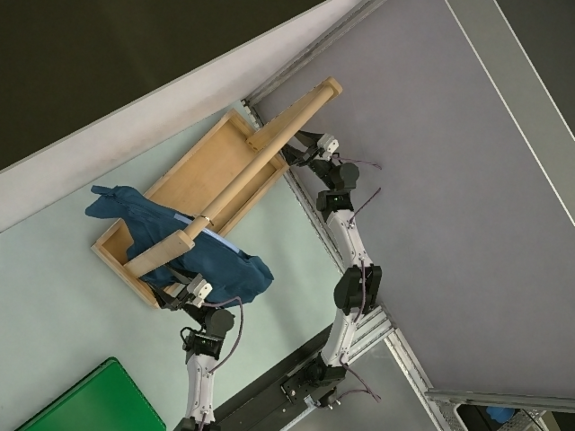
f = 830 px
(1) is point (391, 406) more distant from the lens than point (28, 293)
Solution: yes
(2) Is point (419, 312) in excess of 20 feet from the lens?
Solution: no
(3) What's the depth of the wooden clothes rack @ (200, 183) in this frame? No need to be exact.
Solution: The wooden clothes rack @ (200, 183) has a depth from the camera of 8 feet.
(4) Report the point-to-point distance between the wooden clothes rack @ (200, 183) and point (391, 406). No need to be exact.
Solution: Taking depth into account, the wooden clothes rack @ (200, 183) and point (391, 406) are 3 feet apart.
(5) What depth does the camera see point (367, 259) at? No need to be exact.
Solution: The picture puts point (367, 259) at a depth of 7 feet.
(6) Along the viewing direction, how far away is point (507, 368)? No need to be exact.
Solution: In this image, the depth of point (507, 368) is roughly 7 feet.
